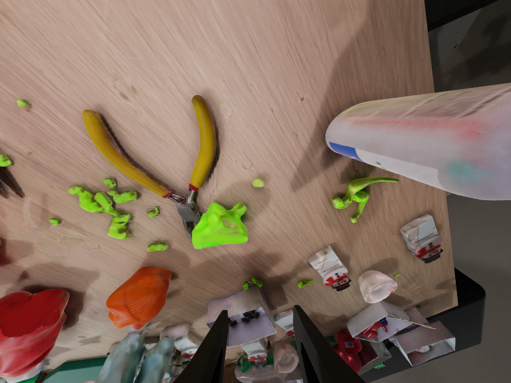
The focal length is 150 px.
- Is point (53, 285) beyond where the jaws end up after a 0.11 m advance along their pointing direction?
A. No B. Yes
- A
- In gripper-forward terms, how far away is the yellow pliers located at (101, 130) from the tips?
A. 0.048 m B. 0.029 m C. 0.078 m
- B
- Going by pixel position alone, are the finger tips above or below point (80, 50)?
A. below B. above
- A
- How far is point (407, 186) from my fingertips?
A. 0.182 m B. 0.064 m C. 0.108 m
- A
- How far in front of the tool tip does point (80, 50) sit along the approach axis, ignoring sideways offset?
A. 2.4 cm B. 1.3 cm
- A
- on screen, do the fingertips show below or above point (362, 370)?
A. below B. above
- B
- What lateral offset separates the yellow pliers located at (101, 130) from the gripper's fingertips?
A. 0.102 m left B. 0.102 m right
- A
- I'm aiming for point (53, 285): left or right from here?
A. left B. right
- A
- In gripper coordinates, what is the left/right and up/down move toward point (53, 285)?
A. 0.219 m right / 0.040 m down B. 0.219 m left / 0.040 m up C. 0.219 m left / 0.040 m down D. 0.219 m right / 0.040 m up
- C
